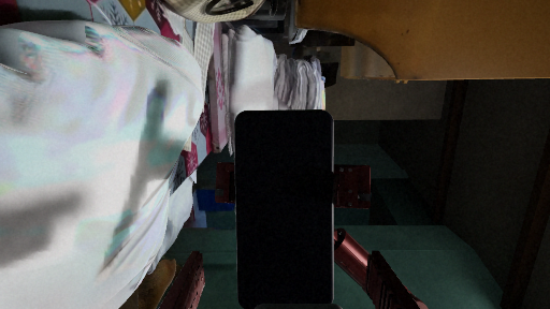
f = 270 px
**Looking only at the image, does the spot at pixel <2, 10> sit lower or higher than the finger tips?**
Higher.

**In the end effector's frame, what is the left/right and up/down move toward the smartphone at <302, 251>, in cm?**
1.4 centimetres to the right, 1.7 centimetres down.

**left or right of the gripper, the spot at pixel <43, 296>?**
Left.

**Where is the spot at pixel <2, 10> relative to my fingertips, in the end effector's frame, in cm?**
21.8 centimetres to the left, 15.6 centimetres up, 10.0 centimetres forward.

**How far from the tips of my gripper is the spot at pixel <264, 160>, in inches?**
2.9 inches.

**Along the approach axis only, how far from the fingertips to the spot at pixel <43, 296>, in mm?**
14 millimetres.

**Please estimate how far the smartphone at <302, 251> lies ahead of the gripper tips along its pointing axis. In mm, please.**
39 millimetres.

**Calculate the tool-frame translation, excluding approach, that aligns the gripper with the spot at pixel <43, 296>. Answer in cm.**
15.7 centimetres to the left, 3.3 centimetres down.

